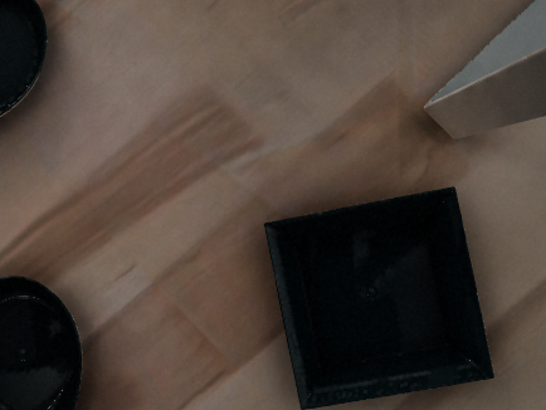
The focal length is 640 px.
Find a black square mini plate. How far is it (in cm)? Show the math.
Pixel: (394, 287)
Endpoints: (283, 319), (475, 281)
Size in pixels = √((475 − 283)² + (319 − 281)²) = 196 px
Real size ≈ 6.2 cm
Depth = focal length × real size ÷ size in pixels = 640 × 6.2 ÷ 196 = 20.2 cm
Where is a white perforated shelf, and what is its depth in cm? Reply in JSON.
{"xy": [520, 87], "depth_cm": 14.6}
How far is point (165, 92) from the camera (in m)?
0.23
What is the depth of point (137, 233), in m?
0.23
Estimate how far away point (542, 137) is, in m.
0.22
